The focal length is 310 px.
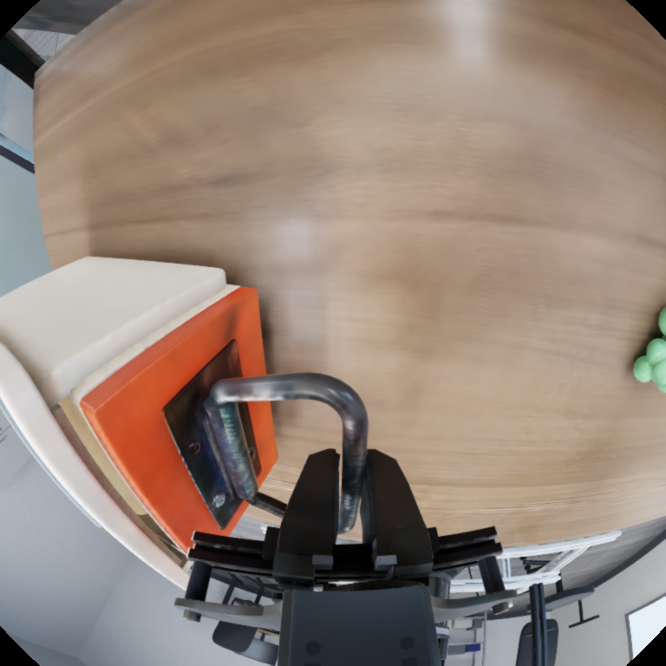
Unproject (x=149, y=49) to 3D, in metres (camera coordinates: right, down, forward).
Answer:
(-0.101, -0.155, 0.093)

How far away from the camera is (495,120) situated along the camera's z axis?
91mm

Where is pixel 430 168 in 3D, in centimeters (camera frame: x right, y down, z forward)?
(4.0, -6.7, 10.8)

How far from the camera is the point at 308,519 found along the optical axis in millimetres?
78

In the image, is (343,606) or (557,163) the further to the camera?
(557,163)

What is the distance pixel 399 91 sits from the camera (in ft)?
0.310

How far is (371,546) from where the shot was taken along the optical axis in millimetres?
77

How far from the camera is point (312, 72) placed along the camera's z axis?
9.6 centimetres

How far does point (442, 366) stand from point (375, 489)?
8.2 cm

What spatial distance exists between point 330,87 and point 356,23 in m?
0.034

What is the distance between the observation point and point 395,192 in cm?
11.6

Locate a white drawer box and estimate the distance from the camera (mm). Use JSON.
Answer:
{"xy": [177, 385], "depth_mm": 91}

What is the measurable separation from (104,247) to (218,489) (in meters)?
0.170

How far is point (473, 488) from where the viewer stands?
0.196 m

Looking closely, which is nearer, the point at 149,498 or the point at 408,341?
the point at 149,498

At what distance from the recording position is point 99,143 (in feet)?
0.410

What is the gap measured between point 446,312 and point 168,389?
0.395ft

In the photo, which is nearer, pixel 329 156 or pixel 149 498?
pixel 149 498
